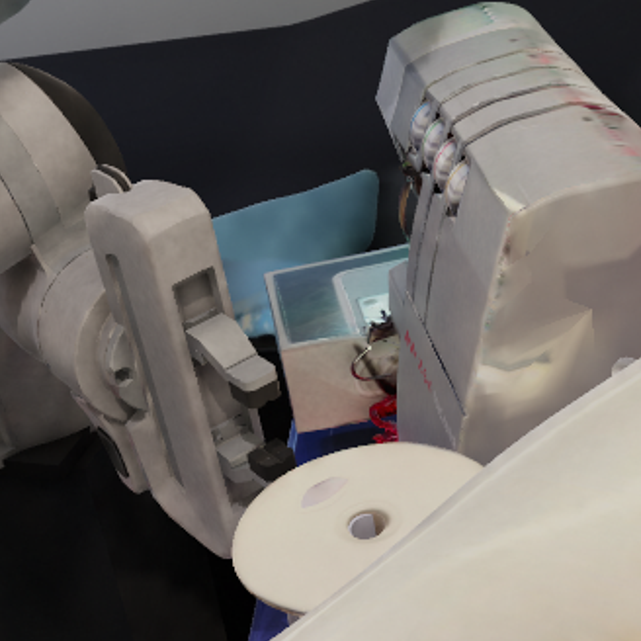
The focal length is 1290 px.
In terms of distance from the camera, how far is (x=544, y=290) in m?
0.592

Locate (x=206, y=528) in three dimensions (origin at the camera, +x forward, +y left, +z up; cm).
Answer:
(67.4, 6.0, -11.0)

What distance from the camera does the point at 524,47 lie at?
2.354 ft

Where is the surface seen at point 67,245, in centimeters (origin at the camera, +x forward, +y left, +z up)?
(69.9, 13.7, 4.1)

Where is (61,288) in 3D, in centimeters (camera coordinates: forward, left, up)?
(68.0, 13.7, 1.7)

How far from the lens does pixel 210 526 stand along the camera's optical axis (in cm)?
66.7

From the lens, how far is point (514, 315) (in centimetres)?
59.7

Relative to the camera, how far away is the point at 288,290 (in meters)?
0.854

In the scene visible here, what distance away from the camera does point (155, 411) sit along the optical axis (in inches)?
26.44

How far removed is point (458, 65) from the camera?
0.718 meters

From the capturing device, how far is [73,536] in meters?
0.964

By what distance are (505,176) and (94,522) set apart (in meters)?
0.481

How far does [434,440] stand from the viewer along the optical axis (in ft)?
2.229
